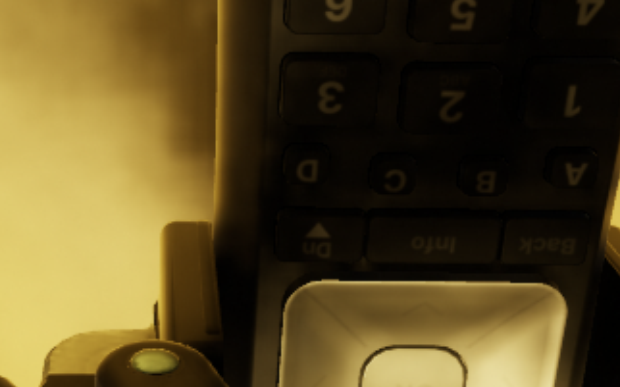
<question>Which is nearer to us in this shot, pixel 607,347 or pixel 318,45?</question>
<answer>Pixel 318,45</answer>
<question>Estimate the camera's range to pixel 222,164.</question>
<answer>0.144 meters</answer>
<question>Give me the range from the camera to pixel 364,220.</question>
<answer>0.140 meters</answer>
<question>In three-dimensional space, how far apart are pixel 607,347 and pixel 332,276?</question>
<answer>0.036 meters</answer>
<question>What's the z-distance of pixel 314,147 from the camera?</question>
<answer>0.136 meters</answer>
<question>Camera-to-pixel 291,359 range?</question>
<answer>0.146 meters</answer>
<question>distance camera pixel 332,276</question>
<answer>0.142 meters</answer>
